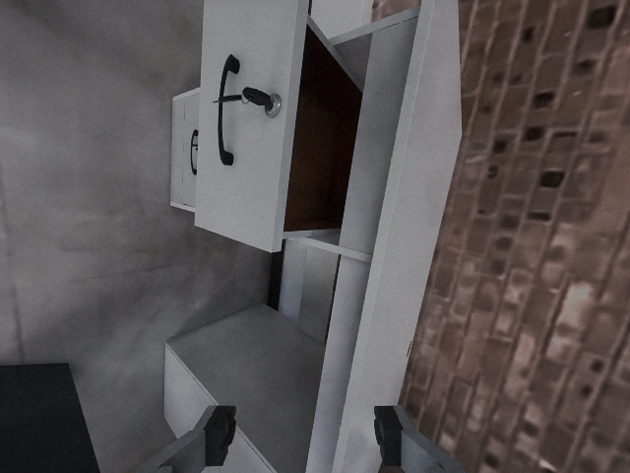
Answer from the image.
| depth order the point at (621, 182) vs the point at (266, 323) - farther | point at (266, 323) |
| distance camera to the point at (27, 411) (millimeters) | 423 |
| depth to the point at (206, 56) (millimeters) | 280 |
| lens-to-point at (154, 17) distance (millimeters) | 578 |
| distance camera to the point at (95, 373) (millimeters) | 637 |
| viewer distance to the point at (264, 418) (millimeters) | 565 |
